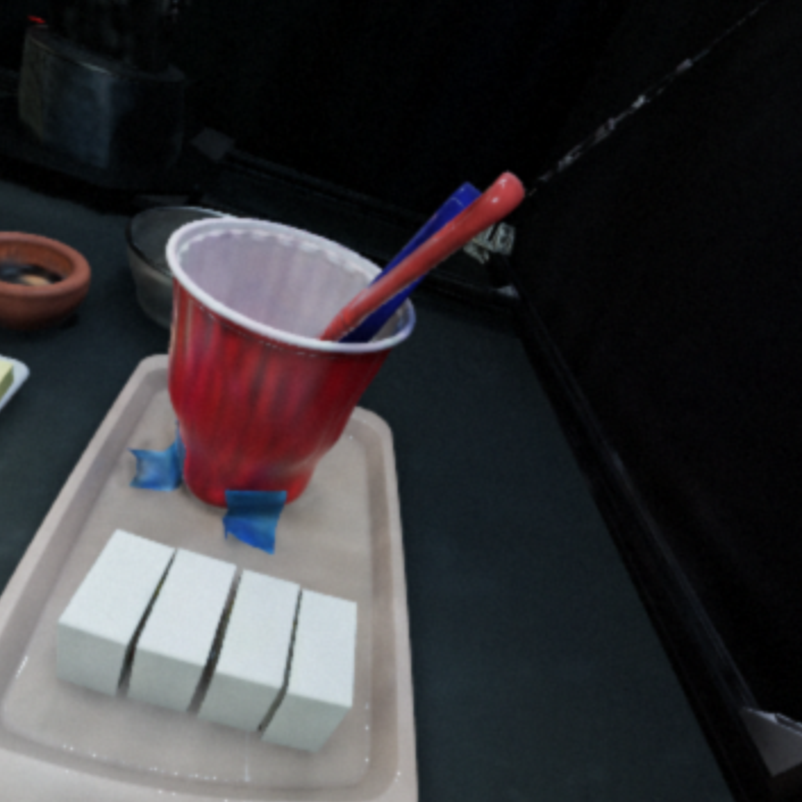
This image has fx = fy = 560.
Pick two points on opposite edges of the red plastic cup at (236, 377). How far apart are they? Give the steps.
Real span ≈ 13.7 cm
Opposite edges: (173, 490), (318, 236)
Span in pixels = sqrt((318 - 173)^2 + (490 - 236)^2) = 292 px
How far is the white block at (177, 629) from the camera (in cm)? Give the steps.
Real span ≈ 2.1 cm
Opposite edges: (147, 620), (213, 641)
Span in pixels = sqrt((213 - 147)^2 + (641 - 620)^2) = 69 px
Depth = focal length * real span / span in pixels = 560 * 2.1 / 69 = 17.0 cm
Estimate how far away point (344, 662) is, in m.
0.18
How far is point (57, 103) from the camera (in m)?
0.44
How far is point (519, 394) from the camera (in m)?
0.45
